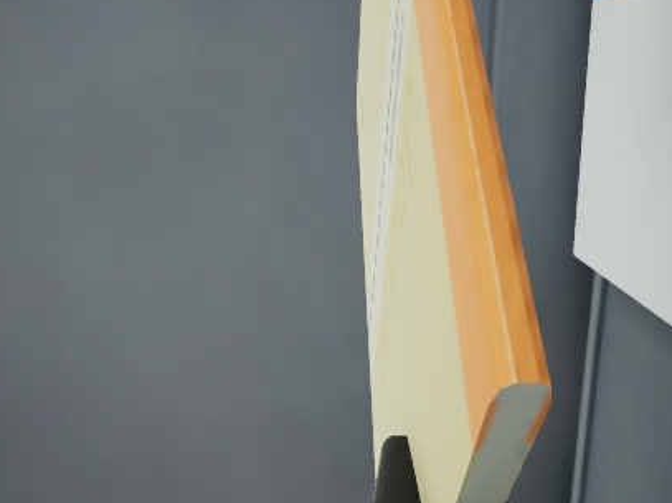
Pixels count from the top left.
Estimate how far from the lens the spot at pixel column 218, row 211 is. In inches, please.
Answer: 14.6 inches
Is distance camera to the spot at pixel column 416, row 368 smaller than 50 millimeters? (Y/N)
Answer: N
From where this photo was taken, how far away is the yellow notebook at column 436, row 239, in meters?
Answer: 0.078 meters
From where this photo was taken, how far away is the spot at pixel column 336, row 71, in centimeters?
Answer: 35.5 centimeters
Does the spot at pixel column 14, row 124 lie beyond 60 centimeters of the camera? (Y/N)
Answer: N
